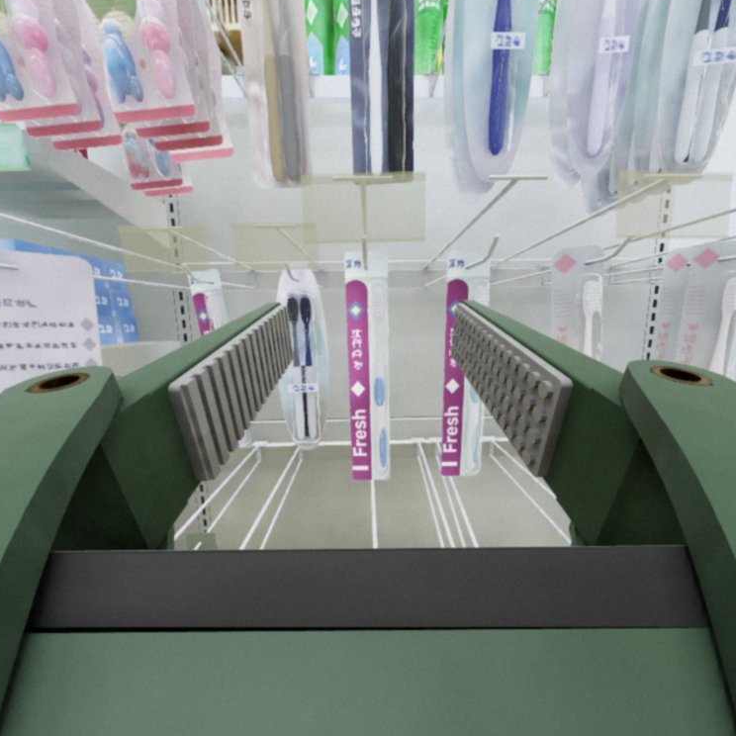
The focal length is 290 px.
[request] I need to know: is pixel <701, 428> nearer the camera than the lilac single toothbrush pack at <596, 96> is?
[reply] yes
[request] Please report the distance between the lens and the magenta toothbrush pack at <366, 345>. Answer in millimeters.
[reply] 300 mm
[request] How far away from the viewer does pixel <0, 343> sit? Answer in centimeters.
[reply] 25.8 cm
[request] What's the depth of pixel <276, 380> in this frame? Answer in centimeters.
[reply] 9.8 cm
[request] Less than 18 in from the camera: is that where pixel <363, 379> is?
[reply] yes
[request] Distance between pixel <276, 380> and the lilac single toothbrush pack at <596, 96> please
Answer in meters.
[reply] 0.359 m
